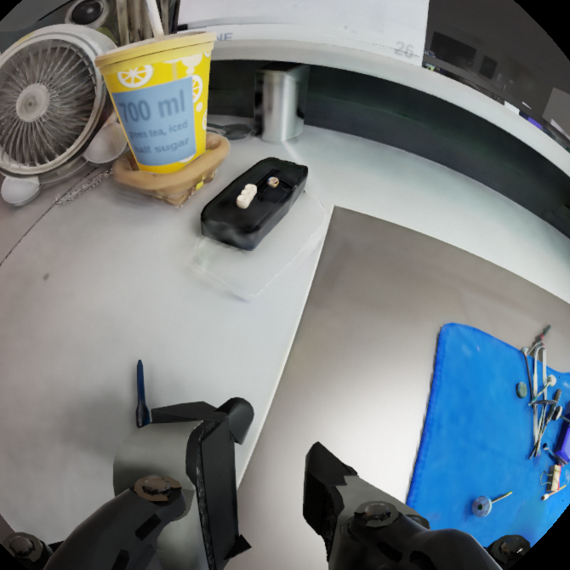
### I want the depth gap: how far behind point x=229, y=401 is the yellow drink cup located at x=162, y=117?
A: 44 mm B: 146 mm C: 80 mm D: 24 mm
C

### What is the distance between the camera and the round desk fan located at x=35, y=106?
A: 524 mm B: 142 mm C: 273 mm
B

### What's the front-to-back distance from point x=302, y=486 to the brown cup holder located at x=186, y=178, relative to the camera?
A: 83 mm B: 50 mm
A

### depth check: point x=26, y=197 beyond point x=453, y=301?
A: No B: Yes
B

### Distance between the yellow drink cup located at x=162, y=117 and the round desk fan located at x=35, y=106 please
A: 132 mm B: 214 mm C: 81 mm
B

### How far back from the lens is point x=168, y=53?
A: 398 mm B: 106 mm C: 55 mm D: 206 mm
B

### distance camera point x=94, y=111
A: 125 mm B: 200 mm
B

